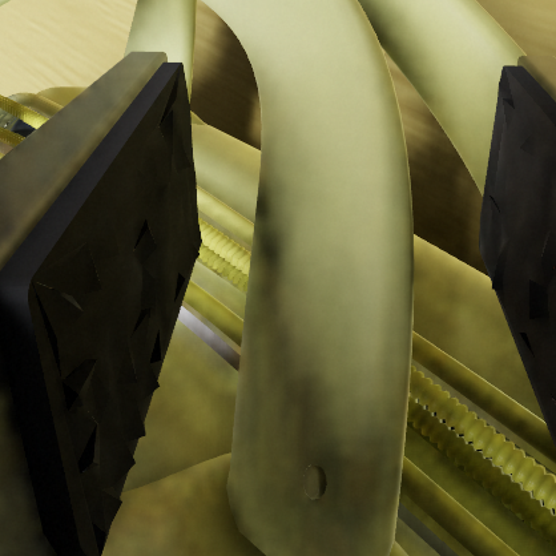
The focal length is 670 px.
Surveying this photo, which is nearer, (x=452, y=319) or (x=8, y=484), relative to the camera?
(x=8, y=484)

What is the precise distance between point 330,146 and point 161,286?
0.023 metres

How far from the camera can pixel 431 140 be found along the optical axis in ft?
0.590

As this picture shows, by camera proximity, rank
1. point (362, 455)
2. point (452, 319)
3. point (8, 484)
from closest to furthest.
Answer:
point (8, 484) < point (362, 455) < point (452, 319)

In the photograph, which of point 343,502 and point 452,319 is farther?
point 452,319

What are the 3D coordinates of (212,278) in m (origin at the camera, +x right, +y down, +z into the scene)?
(-0.012, 0.000, 0.130)

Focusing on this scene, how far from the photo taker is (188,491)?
0.081 metres

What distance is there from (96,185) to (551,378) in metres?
0.040

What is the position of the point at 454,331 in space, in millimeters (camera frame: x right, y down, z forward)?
(31, 9, 115)

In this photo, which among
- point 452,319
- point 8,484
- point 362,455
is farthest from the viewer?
point 452,319

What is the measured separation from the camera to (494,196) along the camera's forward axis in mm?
73

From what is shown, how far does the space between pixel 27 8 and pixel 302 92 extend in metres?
0.311

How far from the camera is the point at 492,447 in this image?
0.092 meters

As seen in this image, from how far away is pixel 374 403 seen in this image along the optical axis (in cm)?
6.2

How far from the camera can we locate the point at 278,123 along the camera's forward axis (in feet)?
0.260

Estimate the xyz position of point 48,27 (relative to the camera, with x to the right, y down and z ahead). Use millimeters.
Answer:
(-111, -123, 323)

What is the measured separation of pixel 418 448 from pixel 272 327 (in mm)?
40

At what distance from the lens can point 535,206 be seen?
5.8 centimetres

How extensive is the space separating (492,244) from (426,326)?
44 millimetres

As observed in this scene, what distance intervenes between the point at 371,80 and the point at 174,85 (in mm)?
21

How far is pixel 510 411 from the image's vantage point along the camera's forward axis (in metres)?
0.100

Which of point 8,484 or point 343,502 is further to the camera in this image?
point 343,502

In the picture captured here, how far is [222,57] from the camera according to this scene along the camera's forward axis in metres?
0.236
